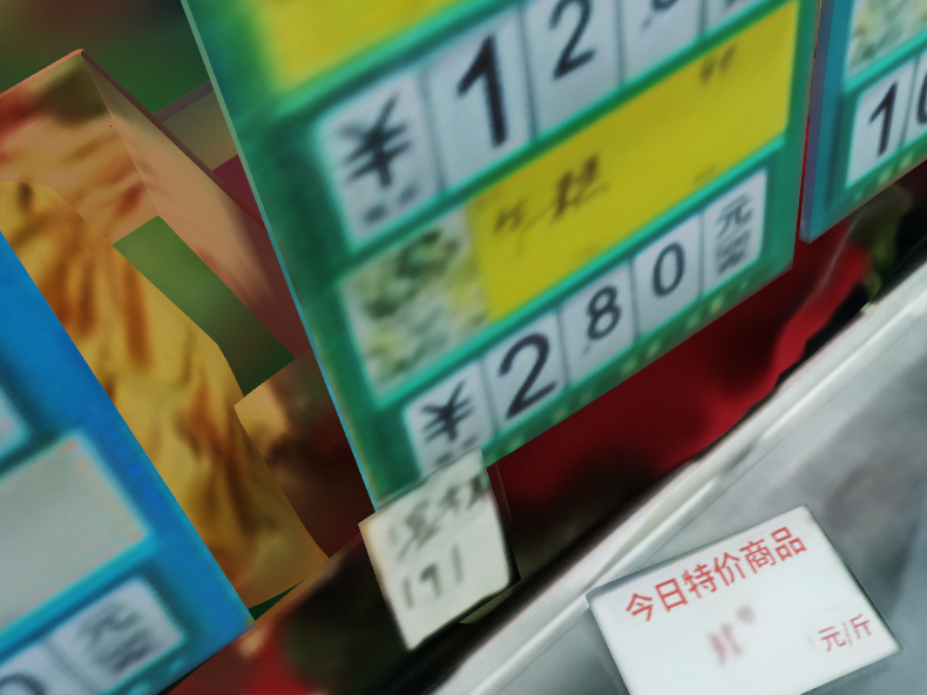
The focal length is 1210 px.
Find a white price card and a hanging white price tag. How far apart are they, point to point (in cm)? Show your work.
White price card: pixel (770, 609), depth ≈ 64.7 cm
Hanging white price tag: pixel (421, 532), depth ≈ 48.1 cm
Gap across the image ≈ 19.7 cm
Depth gap = 64.7 - 48.1 = 16.6 cm
Distance = √(gap across the image² + depth gap²) = √(19.7² + 16.6²) = 25.8 cm
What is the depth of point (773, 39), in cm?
44.0
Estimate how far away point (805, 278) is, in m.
0.659
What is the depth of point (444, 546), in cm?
49.3
